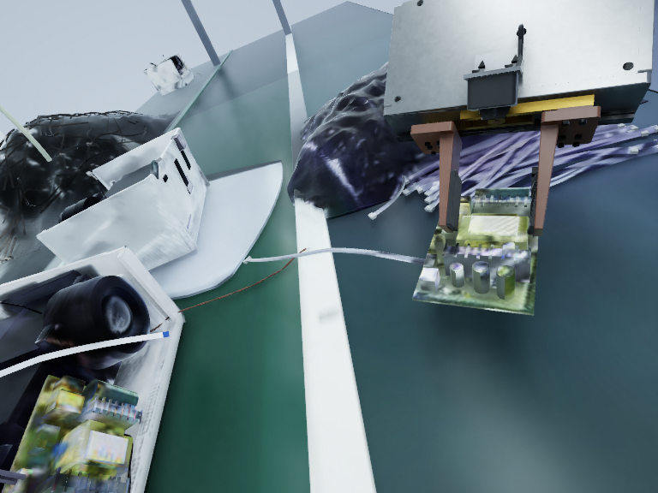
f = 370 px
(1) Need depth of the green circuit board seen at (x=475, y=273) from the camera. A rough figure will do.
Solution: About 22 centimeters
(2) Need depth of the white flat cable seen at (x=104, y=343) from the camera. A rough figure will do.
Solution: About 30 centimeters
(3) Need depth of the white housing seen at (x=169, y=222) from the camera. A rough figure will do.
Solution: About 49 centimeters
